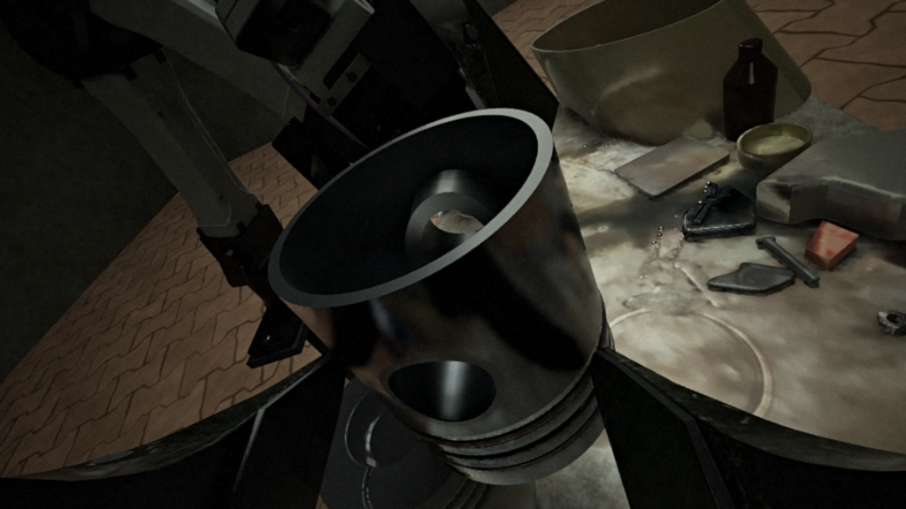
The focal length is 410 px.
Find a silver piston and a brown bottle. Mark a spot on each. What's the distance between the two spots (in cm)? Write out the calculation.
Silver piston: at (450, 366), depth: about 15.6 cm
Brown bottle: at (751, 84), depth: about 42.1 cm
Gap across the image: about 37.4 cm
Depth gap = 42.1 - 15.6 = 26.5 cm
Total distance = sqrt(gap across the image^2 + depth gap^2) = sqrt(37.4^2 + 26.5^2) = 45.8 cm
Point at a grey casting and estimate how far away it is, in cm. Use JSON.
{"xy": [817, 183], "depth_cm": 33.8}
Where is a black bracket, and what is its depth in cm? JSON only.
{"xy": [725, 209], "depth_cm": 39.8}
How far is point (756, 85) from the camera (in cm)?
42.0
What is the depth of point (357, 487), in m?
0.225
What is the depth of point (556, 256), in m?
0.121
